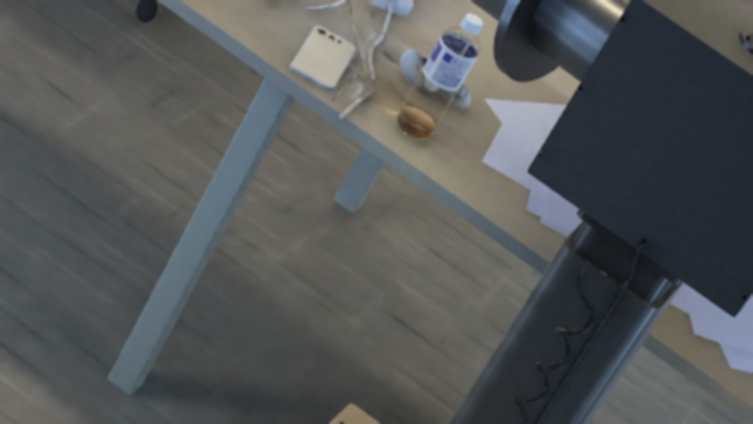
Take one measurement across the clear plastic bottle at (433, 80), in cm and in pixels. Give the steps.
Real size ≈ 6.1 cm
Endpoints: (420, 73), (455, 93)
Size in the image = √((455 - 420)² + (93 - 73)²) = 40 px
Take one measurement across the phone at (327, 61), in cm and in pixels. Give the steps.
Real size ≈ 7.5 cm
Endpoints: (301, 46), (343, 70)
Size in the image = √((343 - 301)² + (70 - 46)²) = 48 px
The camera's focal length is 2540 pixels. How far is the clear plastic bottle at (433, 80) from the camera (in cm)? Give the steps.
Depth = focal length × real size / size in the image = 2540 × 6.1 / 40 = 387.4 cm
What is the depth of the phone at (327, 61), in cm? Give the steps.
Depth = focal length × real size / size in the image = 2540 × 7.5 / 48 = 396.9 cm
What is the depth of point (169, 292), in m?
4.241
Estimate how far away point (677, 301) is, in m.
3.871
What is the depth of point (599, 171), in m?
3.192
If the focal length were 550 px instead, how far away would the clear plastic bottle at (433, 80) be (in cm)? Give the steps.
Depth = focal length × real size / size in the image = 550 × 6.1 / 40 = 83.9 cm
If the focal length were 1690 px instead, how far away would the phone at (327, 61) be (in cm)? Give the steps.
Depth = focal length × real size / size in the image = 1690 × 7.5 / 48 = 264.1 cm
